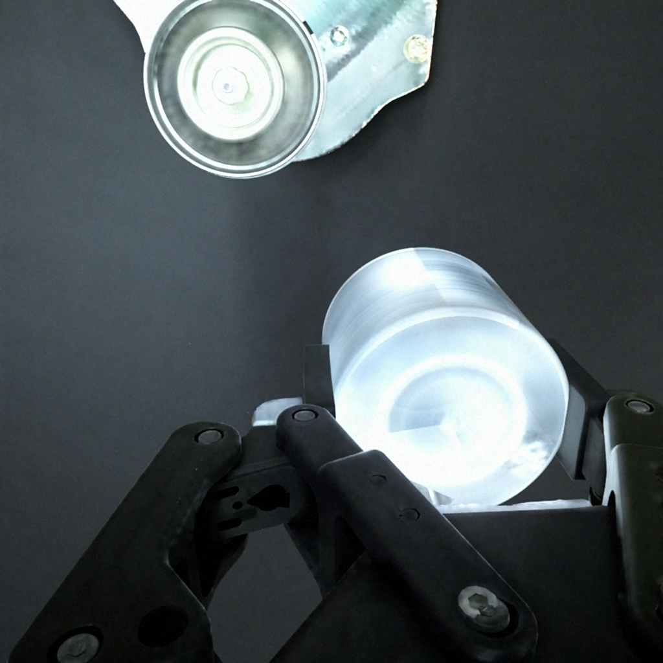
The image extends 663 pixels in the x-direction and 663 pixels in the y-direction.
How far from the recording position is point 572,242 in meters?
0.41

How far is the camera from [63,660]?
7.1 cm

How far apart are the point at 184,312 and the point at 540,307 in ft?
0.83

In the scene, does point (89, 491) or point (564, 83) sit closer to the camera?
point (564, 83)

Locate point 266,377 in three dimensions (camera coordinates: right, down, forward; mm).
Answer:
(-48, 34, 442)

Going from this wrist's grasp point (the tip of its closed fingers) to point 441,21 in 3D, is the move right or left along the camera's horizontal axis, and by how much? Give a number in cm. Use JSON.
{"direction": "right", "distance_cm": 3.9}

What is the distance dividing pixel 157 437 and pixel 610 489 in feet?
1.31

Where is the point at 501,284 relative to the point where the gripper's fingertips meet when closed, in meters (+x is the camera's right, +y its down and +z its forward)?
(0.093, -0.043, 0.250)

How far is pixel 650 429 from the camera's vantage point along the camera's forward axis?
0.12 meters

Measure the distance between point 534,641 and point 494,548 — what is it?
0.02 meters

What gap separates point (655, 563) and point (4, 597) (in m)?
0.57

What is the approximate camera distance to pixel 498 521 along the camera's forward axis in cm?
9.6

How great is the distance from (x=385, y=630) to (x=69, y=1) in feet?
1.26

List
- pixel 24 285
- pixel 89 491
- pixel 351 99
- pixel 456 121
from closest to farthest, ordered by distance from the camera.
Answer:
pixel 351 99
pixel 456 121
pixel 24 285
pixel 89 491

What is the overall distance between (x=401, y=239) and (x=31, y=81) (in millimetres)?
248

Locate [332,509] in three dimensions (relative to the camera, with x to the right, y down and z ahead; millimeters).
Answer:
(0, 29, 99)

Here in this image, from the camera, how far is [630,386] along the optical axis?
460 mm

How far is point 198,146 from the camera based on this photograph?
0.20m

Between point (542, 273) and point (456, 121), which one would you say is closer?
point (456, 121)

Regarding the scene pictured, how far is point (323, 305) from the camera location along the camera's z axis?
1.386 ft

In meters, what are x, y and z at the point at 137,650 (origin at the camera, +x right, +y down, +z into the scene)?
(-0.023, 0.038, 0.072)

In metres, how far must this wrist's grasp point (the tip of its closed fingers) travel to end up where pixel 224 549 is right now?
0.08

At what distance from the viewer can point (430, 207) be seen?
0.40 metres

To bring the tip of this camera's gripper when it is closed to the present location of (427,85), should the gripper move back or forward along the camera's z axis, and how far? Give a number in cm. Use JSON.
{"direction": "forward", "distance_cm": 19.8}

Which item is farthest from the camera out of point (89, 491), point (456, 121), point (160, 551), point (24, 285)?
point (89, 491)

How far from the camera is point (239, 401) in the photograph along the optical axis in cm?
44.8

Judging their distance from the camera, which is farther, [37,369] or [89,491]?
[89,491]
